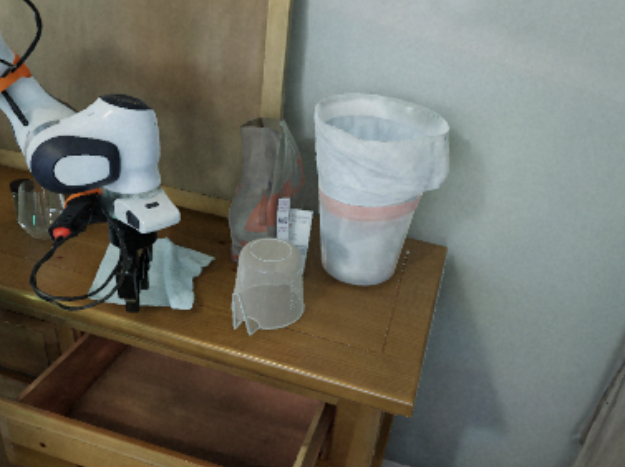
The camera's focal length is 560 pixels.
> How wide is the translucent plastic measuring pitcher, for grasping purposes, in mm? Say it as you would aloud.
one hundred fifteen millimetres
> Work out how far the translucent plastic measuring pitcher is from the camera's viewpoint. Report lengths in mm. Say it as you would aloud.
nine hundred fifty-two millimetres
